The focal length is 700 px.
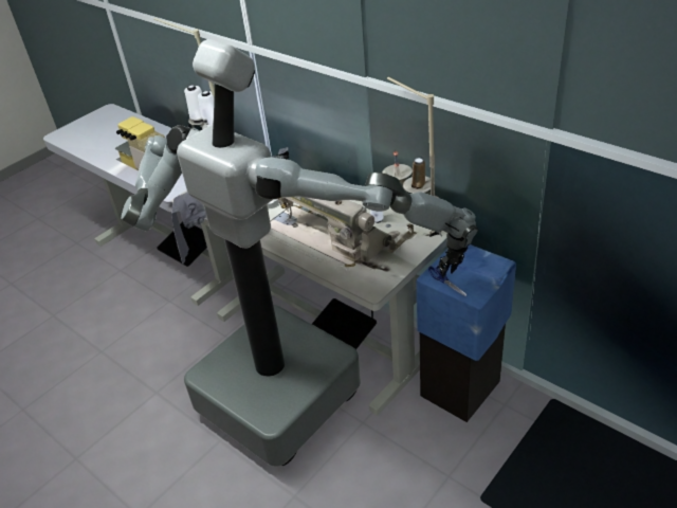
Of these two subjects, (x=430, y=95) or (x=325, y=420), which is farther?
(x=325, y=420)

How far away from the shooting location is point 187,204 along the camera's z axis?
10.219 ft

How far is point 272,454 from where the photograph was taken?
2.82 m

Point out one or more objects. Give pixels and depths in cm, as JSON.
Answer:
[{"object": "beige thread stand", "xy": [398, 170], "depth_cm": 287.4}, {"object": "blue block", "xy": [446, 325], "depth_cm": 273.8}, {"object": "grey trousers", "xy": [196, 213], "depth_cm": 307.4}]

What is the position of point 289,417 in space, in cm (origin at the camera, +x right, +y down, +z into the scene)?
(-19.9, 66.1, 281.6)

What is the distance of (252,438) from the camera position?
2836mm

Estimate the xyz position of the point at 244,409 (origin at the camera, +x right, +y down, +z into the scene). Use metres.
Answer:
(-0.385, 0.638, 2.867)

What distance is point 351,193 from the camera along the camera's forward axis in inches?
86.23

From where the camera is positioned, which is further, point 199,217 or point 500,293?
point 199,217

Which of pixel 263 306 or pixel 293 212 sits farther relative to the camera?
pixel 293 212

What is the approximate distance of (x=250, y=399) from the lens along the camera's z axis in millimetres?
2903

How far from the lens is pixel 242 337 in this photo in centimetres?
318.2

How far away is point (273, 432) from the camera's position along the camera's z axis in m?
2.77

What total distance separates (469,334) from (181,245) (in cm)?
141.2

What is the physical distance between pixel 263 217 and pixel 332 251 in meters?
0.45

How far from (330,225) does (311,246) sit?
16.6 centimetres

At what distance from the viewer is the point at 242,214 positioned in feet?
7.62

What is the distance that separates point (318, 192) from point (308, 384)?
3.434ft
